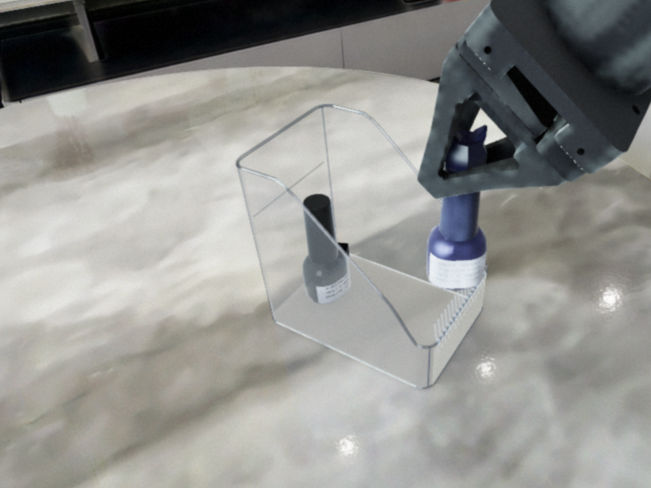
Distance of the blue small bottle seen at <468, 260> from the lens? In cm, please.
28.7 centimeters

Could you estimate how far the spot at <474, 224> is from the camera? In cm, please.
27.9 centimeters

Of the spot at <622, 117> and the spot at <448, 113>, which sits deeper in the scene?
the spot at <448, 113>

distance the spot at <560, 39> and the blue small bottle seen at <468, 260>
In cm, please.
12.9 centimeters

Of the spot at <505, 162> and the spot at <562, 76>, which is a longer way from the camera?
the spot at <505, 162>

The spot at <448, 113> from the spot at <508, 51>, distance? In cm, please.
5.5 centimeters

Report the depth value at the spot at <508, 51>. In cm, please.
17.2 centimeters

